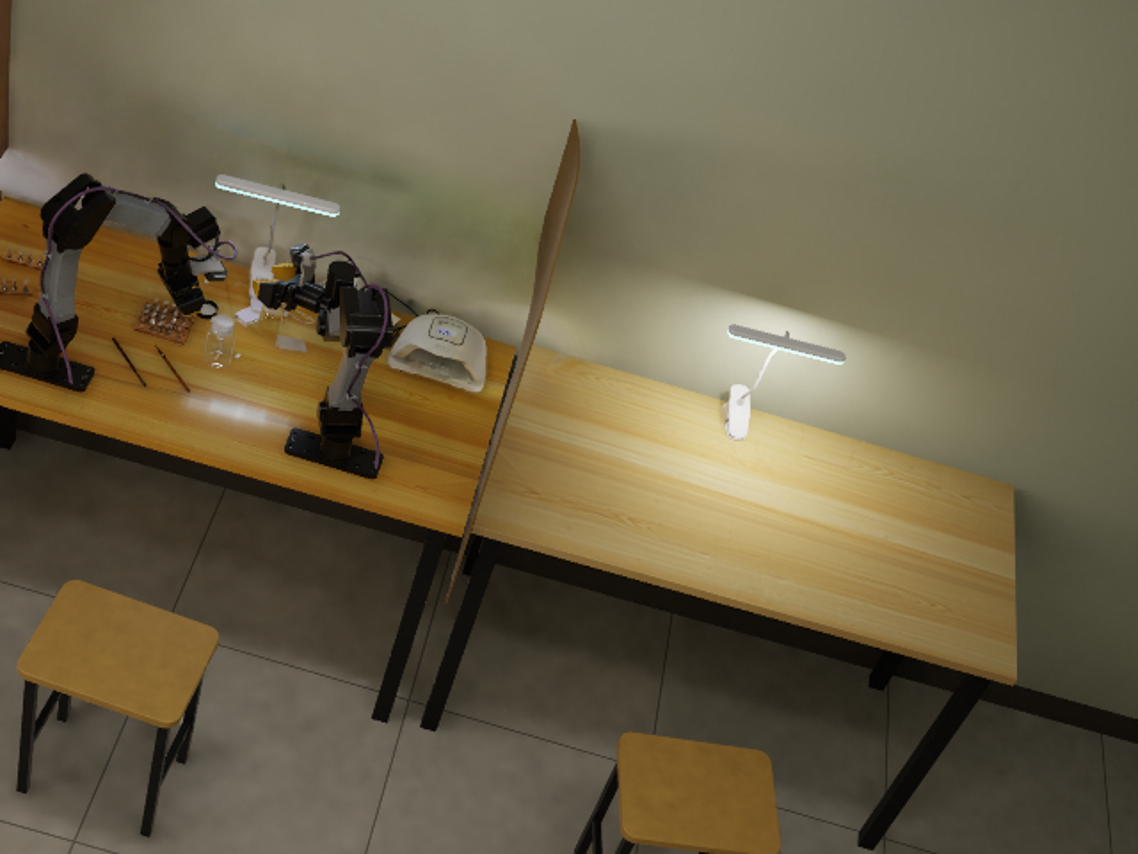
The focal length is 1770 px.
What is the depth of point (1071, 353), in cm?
389.5
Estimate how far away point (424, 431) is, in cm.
379.8
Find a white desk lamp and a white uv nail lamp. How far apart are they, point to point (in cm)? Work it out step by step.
White desk lamp: at (260, 265), depth ≈ 395.7 cm
White uv nail lamp: at (424, 338), depth ≈ 386.3 cm
Offset across the image ≈ 40.9 cm
Depth offset = 395.7 − 386.3 = 9.4 cm
Total distance = √(offset across the image² + depth offset²) = √(40.9² + 9.4²) = 42.0 cm
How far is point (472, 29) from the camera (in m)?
3.551
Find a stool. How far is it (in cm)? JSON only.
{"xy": [146, 650], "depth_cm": 357.9}
